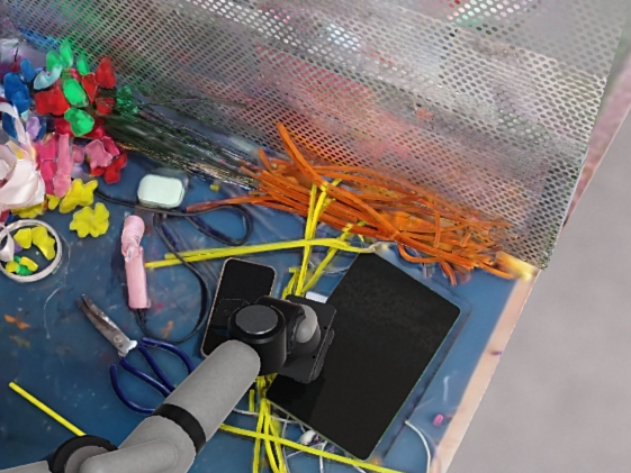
From this vantage point, how far off is the black tablet at (370,383)? Answer in m. I'd estimate 1.76 m.
Which is closest to the camera between the point at (434,326) and the point at (540,278)? That's the point at (434,326).
Camera distance of the point at (348,348)? Answer in m. Roughly 1.78 m.
What's the camera depth reading for the point at (576,258)? Answer in m. It's 2.81 m away.
How much distance separates the camera from the point at (168,144)? Answer in m. Roughly 1.91 m.
